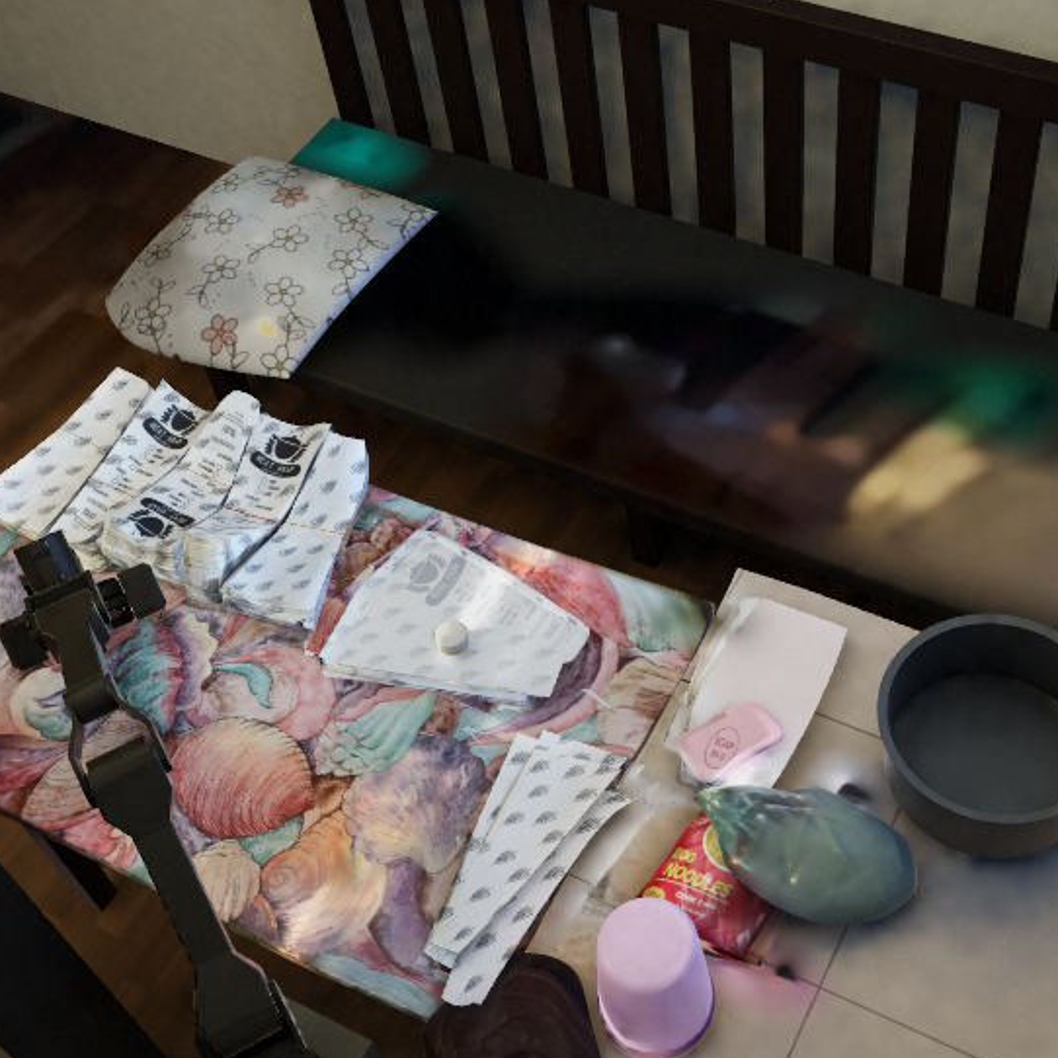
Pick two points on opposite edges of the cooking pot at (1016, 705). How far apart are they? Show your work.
Actual size ≈ 26.9 cm
Edge pixels: (929, 835), (1053, 628)
Size in pixels = √((1053 − 929)² + (835 − 628)²) = 241 px
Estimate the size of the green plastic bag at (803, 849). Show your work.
Actual size ≈ 25.0 cm
Edge pixels: (695, 795), (905, 900)
Size in pixels = √((905 − 695)² + (900 − 795)²) = 235 px
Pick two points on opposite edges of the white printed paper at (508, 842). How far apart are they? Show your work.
Actual size ≈ 25.1 cm
Edge pixels: (433, 936), (577, 759)
Size in pixels = √((577 − 433)² + (936 − 759)²) = 228 px
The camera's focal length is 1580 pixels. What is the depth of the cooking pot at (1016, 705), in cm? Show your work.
Distance from the camera = focal length × actual size / size in pixels = 1580 × 26.9 / 241 = 176.4 cm
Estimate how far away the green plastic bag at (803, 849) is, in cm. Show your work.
Distance from the camera = focal length × actual size / size in pixels = 1580 × 25.0 / 235 = 168.1 cm
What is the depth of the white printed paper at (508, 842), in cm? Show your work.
Distance from the camera = focal length × actual size / size in pixels = 1580 × 25.1 / 228 = 173.9 cm
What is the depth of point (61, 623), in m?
1.702
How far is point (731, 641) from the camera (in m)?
1.887
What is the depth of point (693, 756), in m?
1.776
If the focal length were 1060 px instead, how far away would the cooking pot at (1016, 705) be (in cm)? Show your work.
Distance from the camera = focal length × actual size / size in pixels = 1060 × 26.9 / 241 = 118.3 cm
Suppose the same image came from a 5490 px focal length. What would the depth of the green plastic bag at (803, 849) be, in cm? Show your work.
Distance from the camera = focal length × actual size / size in pixels = 5490 × 25.0 / 235 = 584.0 cm
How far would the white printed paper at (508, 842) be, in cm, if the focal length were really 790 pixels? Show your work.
Distance from the camera = focal length × actual size / size in pixels = 790 × 25.1 / 228 = 87.0 cm
